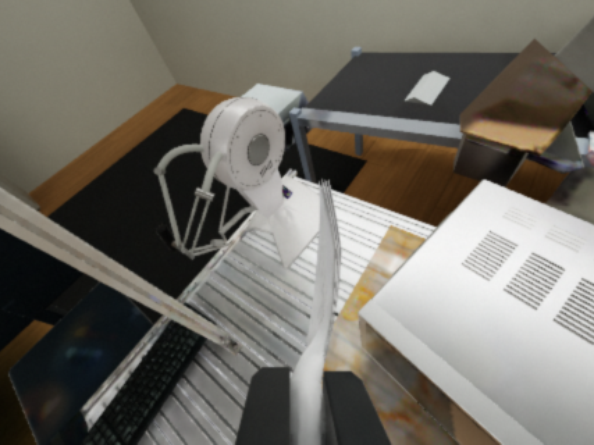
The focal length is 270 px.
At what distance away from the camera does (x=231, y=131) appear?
0.566m

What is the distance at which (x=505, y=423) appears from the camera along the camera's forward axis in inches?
11.49

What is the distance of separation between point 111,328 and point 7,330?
37.3cm

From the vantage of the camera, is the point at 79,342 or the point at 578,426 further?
the point at 79,342

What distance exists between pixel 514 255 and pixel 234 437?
1.994 feet

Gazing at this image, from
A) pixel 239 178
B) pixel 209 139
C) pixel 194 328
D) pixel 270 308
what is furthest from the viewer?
pixel 270 308

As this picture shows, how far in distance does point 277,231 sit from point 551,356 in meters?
0.624

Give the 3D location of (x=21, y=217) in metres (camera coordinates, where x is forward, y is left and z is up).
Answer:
(0.268, 0.279, 0.005)

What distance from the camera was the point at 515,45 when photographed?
131.6 cm

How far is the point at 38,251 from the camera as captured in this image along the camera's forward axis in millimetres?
988

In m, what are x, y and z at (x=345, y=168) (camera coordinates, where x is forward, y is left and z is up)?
(1.939, -0.342, 0.381)

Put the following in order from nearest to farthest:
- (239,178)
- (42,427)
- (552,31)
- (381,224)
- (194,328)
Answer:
(194,328)
(239,178)
(381,224)
(42,427)
(552,31)

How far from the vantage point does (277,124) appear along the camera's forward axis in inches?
26.46

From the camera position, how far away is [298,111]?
1218 mm

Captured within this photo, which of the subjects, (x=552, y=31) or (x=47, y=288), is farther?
(x=552, y=31)

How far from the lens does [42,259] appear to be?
3.305ft

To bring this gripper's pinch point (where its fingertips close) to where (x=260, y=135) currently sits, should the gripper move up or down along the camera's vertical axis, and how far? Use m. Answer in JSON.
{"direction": "up", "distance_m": 0.256}

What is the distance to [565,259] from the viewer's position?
370 mm

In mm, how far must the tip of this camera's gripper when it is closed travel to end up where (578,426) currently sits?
374

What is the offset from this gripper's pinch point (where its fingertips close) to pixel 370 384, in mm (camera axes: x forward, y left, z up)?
(481, -148, -280)

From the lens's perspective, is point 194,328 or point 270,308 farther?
point 270,308

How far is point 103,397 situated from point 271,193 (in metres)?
0.658

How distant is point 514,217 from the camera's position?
418mm

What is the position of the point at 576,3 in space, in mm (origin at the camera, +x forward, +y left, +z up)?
(1119, -1113, 875)

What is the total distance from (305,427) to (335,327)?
24.03 inches

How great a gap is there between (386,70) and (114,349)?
1659mm

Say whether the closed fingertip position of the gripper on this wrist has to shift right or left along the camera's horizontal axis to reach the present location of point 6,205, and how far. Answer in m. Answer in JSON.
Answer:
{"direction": "left", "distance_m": 0.278}
